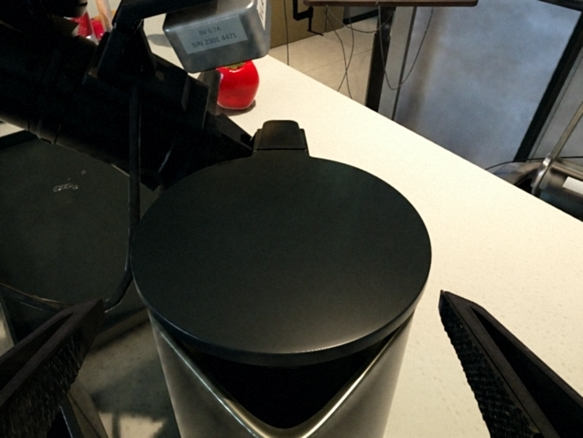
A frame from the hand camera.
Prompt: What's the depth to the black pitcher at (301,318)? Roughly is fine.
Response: That's 13 cm.

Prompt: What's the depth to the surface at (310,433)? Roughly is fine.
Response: That's 12 cm.

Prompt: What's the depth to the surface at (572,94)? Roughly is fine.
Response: That's 145 cm.

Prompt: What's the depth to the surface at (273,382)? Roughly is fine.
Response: That's 29 cm.

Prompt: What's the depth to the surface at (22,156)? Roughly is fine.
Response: That's 51 cm.

